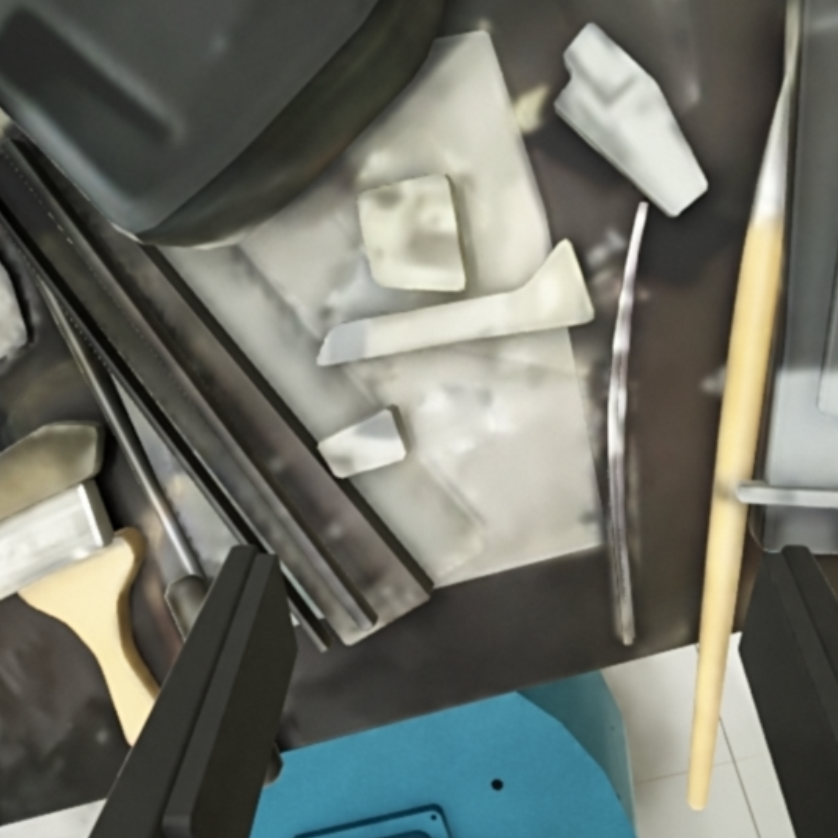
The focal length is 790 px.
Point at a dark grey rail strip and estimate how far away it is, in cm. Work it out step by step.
Location: (311, 498)
Opposite edges: (0, 155), (387, 624)
Size in the image = sqrt((387 - 0)**2 + (624 - 155)**2) = 608 px
Real size ~ 24.5 cm
Distance from the camera = focal length * real size / size in the image = 790 * 24.5 / 608 = 31.8 cm
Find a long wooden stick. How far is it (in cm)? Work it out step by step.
Location: (714, 608)
Opposite edges: (687, 800), (787, 74)
Size in the image = sqrt((787 - 687)**2 + (800 - 74)**2) = 733 px
Real size ~ 29.5 cm
Distance from the camera = focal length * real size / size in the image = 790 * 29.5 / 733 = 31.8 cm
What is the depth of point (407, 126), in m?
0.309
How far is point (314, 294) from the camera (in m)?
0.324
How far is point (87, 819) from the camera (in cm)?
123.3
